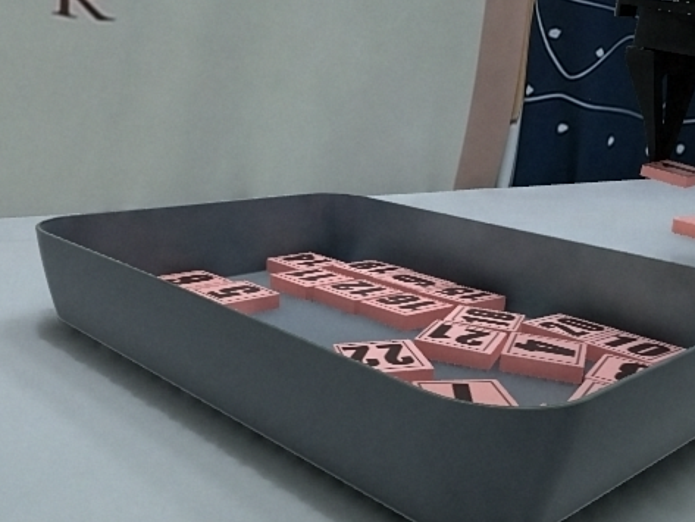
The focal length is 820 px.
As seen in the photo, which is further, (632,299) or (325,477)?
(632,299)

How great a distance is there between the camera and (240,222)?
0.434m

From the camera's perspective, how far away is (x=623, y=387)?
0.654ft

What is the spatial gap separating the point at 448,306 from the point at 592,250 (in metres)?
0.067

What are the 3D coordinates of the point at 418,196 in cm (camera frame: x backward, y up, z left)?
(-74.6, 5.9, -6.4)

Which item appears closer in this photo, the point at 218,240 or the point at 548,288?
the point at 548,288

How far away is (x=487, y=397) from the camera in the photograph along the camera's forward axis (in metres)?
0.264

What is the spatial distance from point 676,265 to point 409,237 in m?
0.147

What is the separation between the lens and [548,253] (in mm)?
371

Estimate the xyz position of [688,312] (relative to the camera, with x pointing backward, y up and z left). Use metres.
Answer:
(-0.324, -0.021, -0.136)

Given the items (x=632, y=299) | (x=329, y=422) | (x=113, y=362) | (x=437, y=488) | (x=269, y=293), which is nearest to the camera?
(x=437, y=488)

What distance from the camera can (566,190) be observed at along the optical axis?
0.825 metres

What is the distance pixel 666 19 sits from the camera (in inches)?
17.87

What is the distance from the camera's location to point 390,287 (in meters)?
0.400

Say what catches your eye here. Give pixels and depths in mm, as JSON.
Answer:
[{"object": "pink number tile", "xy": [661, 172], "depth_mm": 482}, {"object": "dark grey tray", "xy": [282, 355], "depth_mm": 229}]

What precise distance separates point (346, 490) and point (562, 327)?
148 mm

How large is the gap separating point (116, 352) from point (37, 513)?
0.391 feet

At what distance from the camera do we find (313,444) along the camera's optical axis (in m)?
0.231
